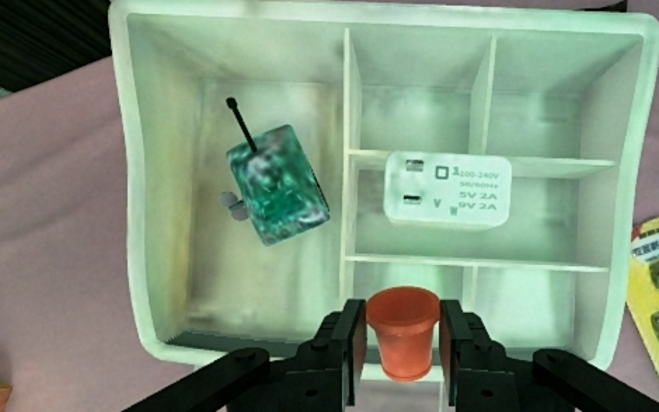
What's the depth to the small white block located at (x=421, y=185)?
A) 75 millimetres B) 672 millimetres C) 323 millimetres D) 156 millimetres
D
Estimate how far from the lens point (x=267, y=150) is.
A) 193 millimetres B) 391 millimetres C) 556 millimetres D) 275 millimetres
A
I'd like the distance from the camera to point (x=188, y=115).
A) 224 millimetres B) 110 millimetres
A
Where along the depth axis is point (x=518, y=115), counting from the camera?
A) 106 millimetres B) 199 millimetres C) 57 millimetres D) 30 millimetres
B
